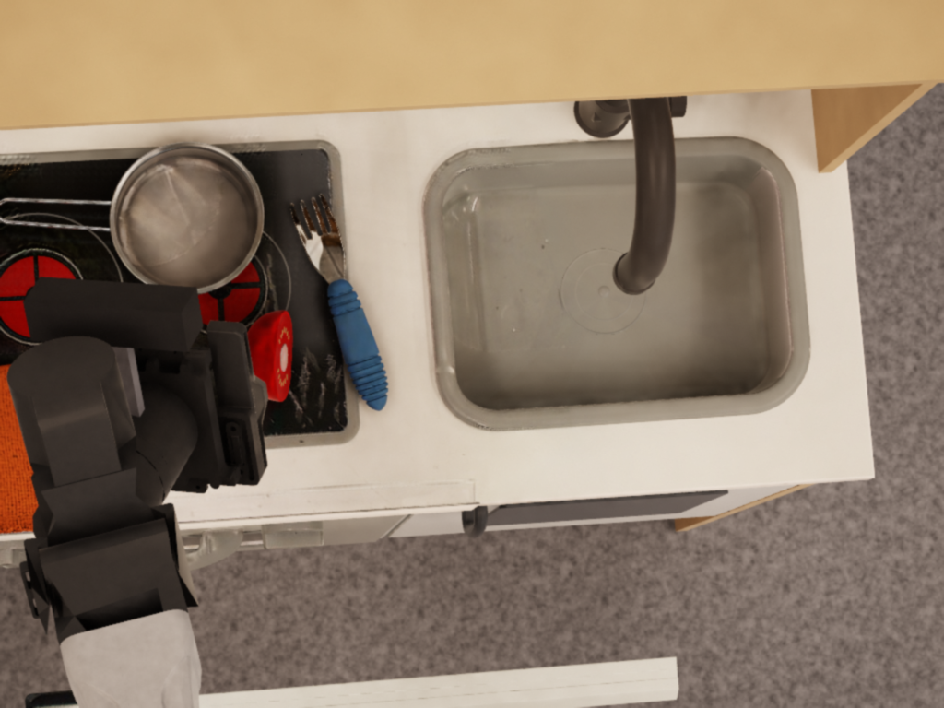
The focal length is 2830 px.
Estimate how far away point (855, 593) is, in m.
2.466
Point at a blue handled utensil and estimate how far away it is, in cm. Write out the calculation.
Position in the image: (366, 355)
Endpoints: (320, 236), (382, 408)
Span in the image = √((382 - 320)² + (408 - 236)²) = 183 px
Actual span ≈ 11.8 cm
Depth = focal length · actual span / span in the image = 2830 · 11.8 / 183 = 182.5 cm
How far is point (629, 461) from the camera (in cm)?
181.2
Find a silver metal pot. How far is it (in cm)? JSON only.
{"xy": [211, 198], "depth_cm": 180.1}
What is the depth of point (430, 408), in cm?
180.3
